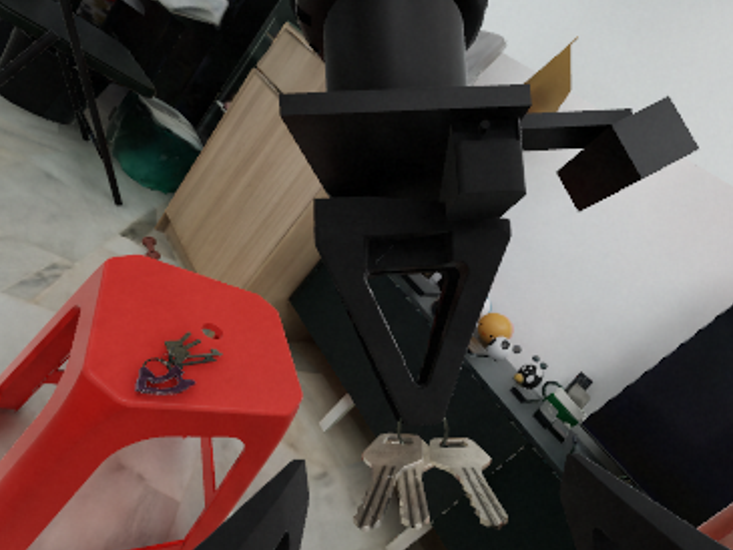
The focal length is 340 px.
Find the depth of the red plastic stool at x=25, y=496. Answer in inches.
around 15.9 inches
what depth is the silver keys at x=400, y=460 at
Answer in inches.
around 4.6 inches
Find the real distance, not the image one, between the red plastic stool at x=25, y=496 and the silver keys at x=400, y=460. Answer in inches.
around 19.6 inches
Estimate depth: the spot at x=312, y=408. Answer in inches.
around 48.6 inches
